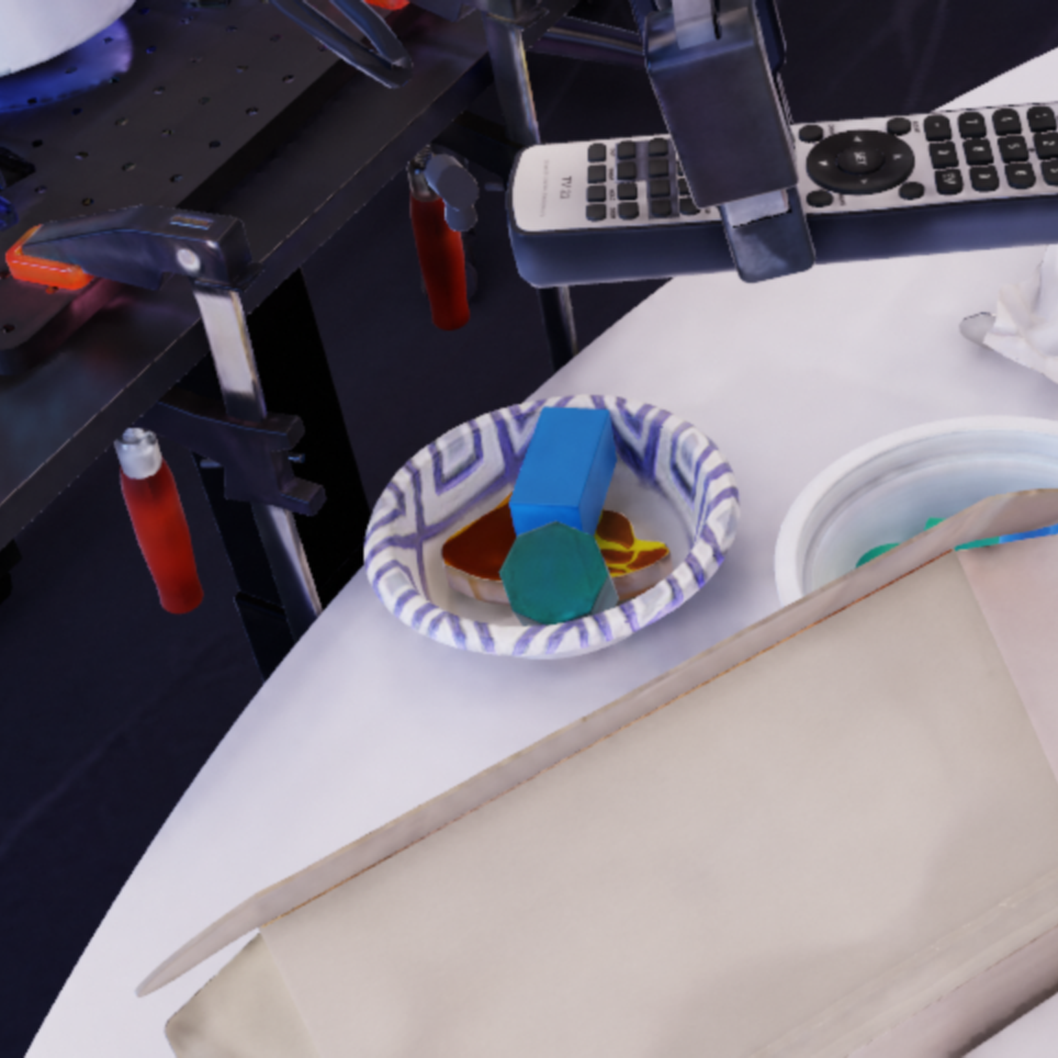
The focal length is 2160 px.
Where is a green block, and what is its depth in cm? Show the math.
Location: (537, 592)
Edge pixels: (506, 593), (602, 557)
Apparent size = √((602 − 506)² + (593 − 557)²) = 103 px
True size ≈ 3.9 cm
Distance = focal length × true size / apparent size = 2160 × 3.9 / 103 = 81.8 cm
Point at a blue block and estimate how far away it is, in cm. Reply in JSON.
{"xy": [583, 467], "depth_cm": 86.5}
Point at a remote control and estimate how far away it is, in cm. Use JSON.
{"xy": [847, 195], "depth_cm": 60.0}
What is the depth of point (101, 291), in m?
0.823
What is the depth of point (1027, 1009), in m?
0.694
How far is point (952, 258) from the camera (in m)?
1.010
